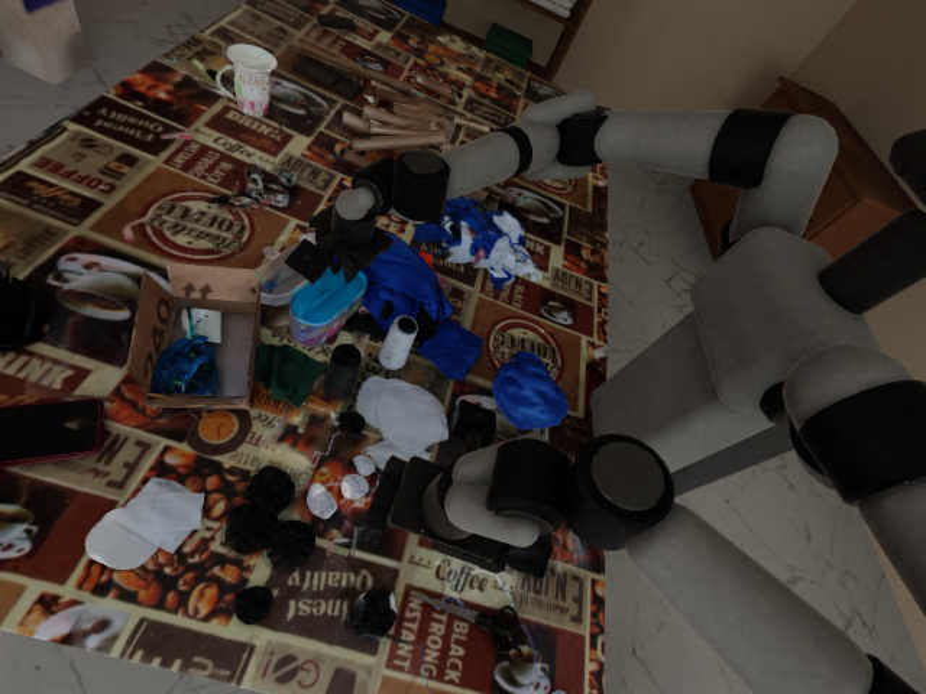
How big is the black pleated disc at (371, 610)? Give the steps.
Real size ≈ 5.5 cm
Edge pixels: (358, 597), (390, 629)
Apparent size = √((390 − 358)² + (629 − 597)²) = 45 px
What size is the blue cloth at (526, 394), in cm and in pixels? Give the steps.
Real size ≈ 13.4 cm
Edge pixels: (526, 358), (526, 429)
Apparent size = 429 − 358 = 71 px
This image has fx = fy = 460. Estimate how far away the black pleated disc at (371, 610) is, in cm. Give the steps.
Depth = focal length × real size / apparent size = 460 × 5.5 / 45 = 56.2 cm
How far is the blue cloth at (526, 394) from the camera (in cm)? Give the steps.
Depth = focal length × real size / apparent size = 460 × 13.4 / 71 = 86.8 cm
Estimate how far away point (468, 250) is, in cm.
96.0
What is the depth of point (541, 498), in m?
0.308
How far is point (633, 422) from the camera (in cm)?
68.7
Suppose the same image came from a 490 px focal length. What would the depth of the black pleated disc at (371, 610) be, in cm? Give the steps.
Depth = focal length × real size / apparent size = 490 × 5.5 / 45 = 59.9 cm
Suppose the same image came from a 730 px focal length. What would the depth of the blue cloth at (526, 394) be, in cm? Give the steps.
Depth = focal length × real size / apparent size = 730 × 13.4 / 71 = 137.8 cm
